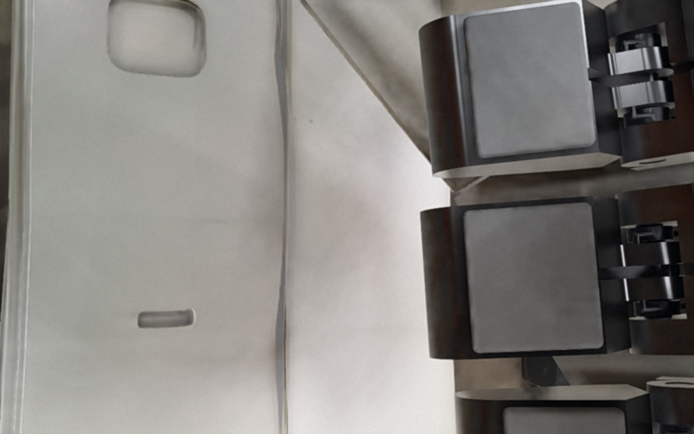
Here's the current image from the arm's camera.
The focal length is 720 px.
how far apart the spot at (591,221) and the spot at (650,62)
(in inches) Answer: 1.3 inches
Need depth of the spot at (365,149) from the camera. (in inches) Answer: 14.4 inches
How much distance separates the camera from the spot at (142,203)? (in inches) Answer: 12.2 inches
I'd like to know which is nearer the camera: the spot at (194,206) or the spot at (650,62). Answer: The spot at (650,62)
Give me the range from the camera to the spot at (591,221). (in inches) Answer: 5.1 inches
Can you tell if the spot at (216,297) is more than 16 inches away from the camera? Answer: No
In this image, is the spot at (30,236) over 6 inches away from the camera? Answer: Yes
